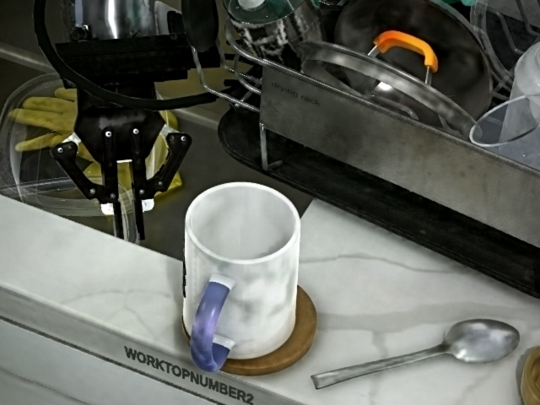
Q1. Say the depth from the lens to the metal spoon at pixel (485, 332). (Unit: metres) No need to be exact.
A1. 1.08

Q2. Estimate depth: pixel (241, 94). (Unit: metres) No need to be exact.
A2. 1.28

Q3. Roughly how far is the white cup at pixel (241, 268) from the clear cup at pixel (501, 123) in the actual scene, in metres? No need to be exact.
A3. 0.24

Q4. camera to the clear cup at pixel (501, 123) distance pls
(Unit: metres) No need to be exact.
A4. 1.09

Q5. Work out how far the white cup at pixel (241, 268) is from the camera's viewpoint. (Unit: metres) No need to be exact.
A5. 0.99

